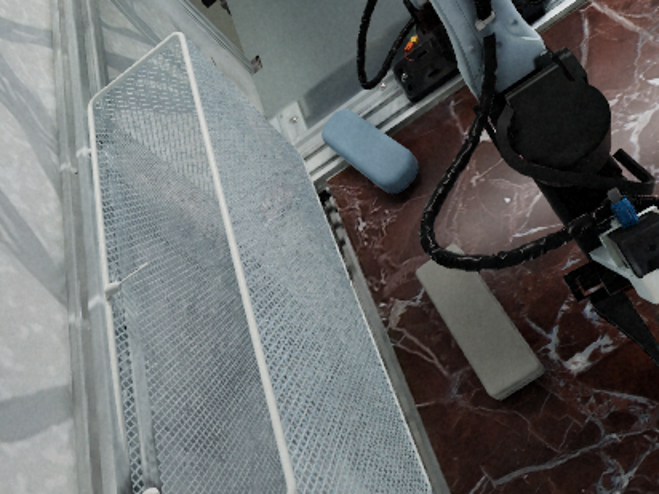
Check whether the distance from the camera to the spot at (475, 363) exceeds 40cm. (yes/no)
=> yes
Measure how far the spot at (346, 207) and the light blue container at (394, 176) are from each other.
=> 9.4cm
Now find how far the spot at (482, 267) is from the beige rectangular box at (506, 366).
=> 23.6cm
